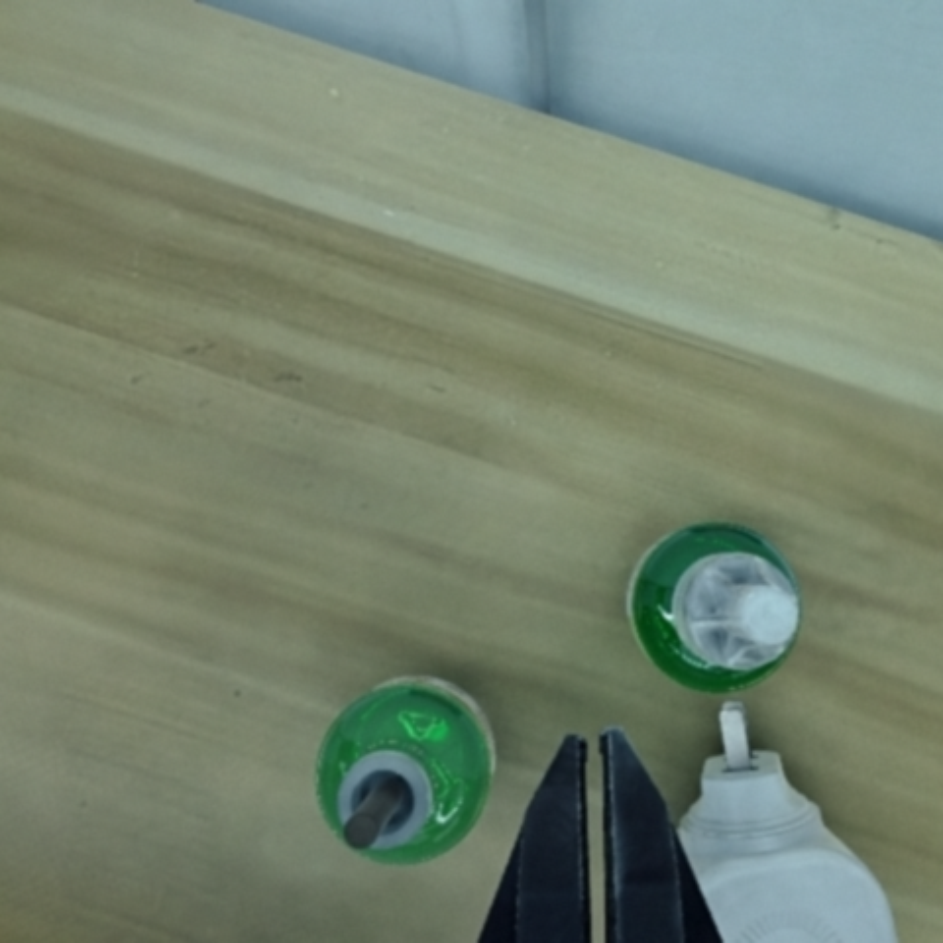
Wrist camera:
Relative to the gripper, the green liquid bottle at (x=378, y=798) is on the left.
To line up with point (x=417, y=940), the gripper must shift left.
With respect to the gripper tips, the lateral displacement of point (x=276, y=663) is 9 centimetres left.
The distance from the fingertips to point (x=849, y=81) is 20 centimetres.
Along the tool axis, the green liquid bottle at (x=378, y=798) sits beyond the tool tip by 3 centimetres.
